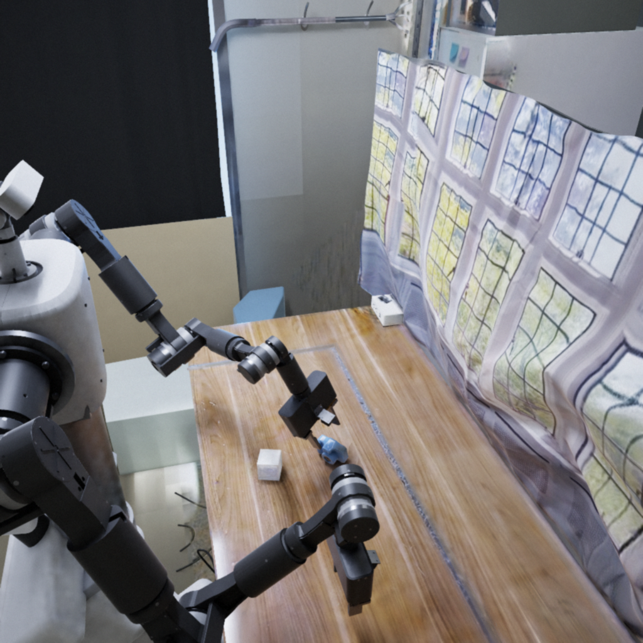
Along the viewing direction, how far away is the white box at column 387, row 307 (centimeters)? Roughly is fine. 203 cm.
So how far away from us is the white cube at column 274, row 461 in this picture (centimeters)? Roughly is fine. 141 cm.
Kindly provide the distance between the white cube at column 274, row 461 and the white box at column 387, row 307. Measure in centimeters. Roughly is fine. 81 cm.
